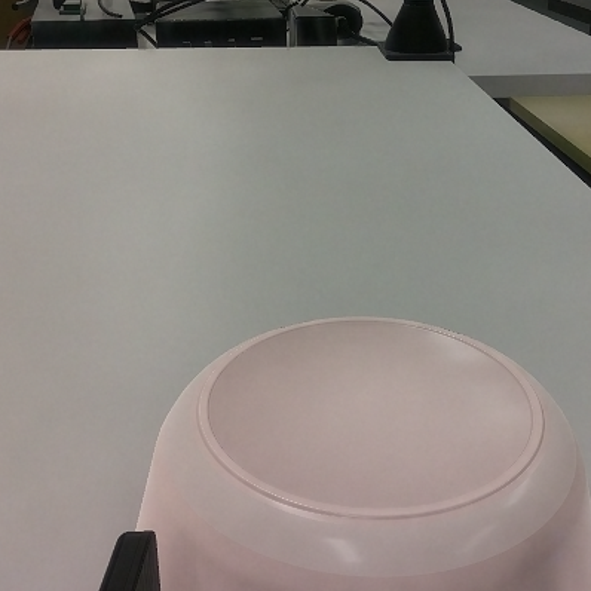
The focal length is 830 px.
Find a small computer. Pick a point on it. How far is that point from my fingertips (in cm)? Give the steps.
Where the fingertips would meet: pixel (387, 524), depth ≈ 16.8 cm
Small computer: pixel (227, 23), depth ≈ 88.7 cm
Ahead = object depth - fingertip depth = 88.7 - 16.8 = 71.9 cm
Right of the fingertips ≈ -11.5 cm
Down from the fingertips ≈ -32.1 cm
Total distance = √(ahead² + right² + down²) = √(71.9² + (-11.5)² + (-32.1)²) = 79.6 cm
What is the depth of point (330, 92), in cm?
65.9
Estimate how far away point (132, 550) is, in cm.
14.4
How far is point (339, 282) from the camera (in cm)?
35.5
